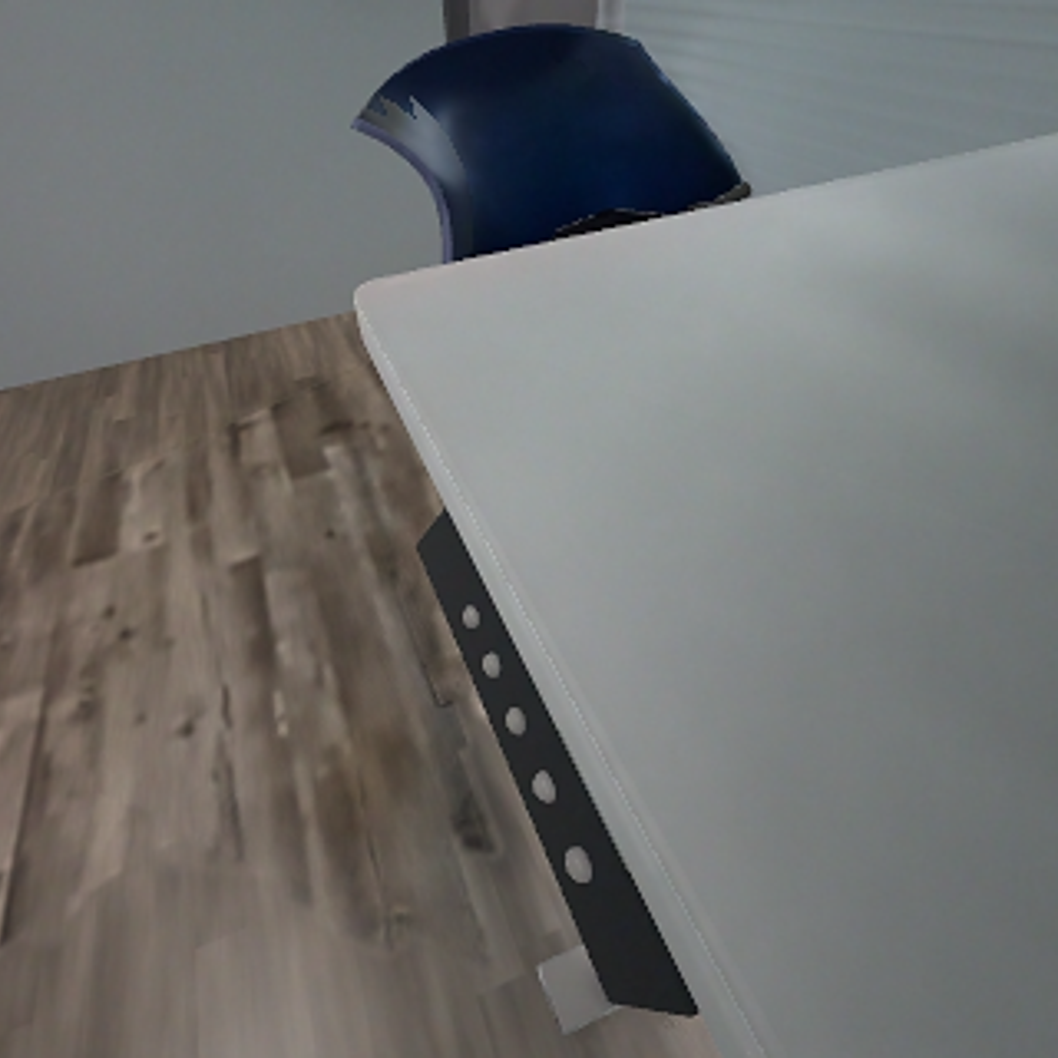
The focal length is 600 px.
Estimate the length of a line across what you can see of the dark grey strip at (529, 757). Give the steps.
Real size ≈ 13.9 cm
Edges: (419, 538), (656, 1011)
Size in pixels = √((656 − 419)² + (1011 − 538)²) = 529 px
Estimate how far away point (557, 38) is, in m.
0.716
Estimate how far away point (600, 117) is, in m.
0.830
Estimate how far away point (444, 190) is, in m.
0.703
